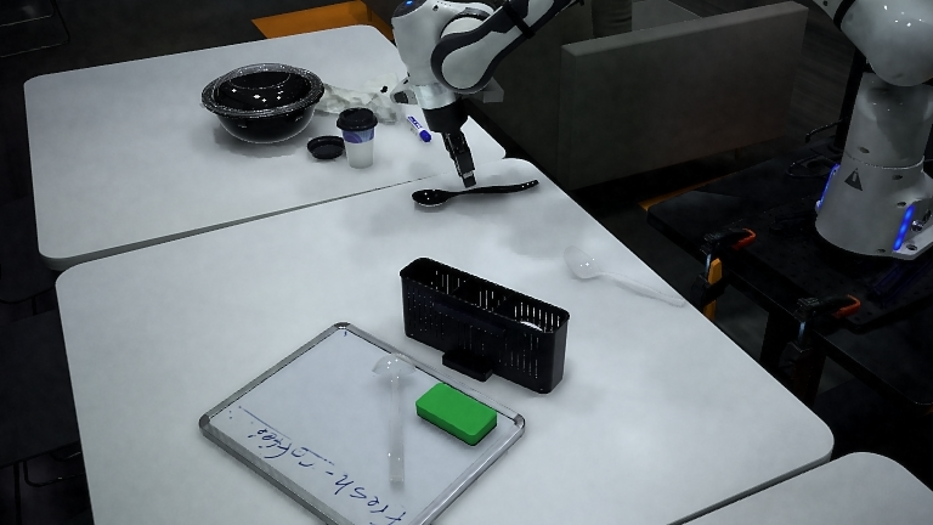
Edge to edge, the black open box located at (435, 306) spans 0.14m.
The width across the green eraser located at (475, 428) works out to 0.06m.
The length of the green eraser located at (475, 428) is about 0.11m.
